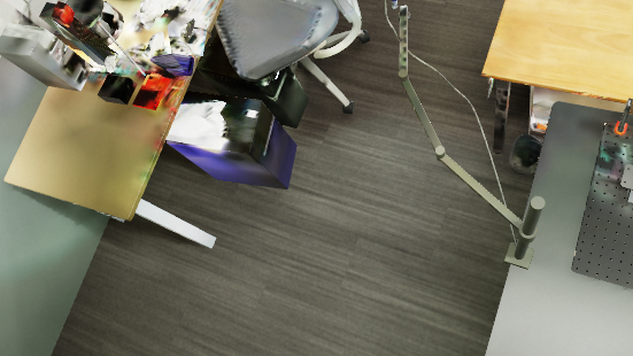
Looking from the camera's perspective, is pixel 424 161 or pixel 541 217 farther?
pixel 424 161

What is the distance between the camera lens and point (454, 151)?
255.7 cm

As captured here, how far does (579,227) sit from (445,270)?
0.885 meters

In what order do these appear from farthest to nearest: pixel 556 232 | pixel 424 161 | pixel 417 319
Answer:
pixel 424 161 > pixel 417 319 > pixel 556 232

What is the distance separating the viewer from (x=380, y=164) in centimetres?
263.1

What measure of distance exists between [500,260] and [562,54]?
0.944 meters

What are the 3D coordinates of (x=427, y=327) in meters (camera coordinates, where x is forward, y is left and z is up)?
(2.344, -0.464, -0.623)

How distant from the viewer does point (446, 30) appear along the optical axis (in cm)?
276.4

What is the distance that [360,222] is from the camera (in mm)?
2569

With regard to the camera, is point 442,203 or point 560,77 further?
point 442,203

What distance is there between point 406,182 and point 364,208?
8.79 inches

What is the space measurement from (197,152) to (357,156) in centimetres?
74.9

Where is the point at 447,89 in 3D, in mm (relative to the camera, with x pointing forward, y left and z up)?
(2663, -618, 420)

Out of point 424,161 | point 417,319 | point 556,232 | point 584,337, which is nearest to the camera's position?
point 584,337

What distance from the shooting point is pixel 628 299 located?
58.42 inches

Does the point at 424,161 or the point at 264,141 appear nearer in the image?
the point at 264,141

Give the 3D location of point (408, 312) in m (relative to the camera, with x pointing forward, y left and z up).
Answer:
(2.384, -0.389, -0.571)

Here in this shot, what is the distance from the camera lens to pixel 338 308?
247.0 cm

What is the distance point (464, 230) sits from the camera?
2432 millimetres

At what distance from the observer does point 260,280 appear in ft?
8.553

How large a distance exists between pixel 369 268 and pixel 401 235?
201 millimetres

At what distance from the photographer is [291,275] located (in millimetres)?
2576

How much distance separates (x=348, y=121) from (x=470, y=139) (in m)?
0.583
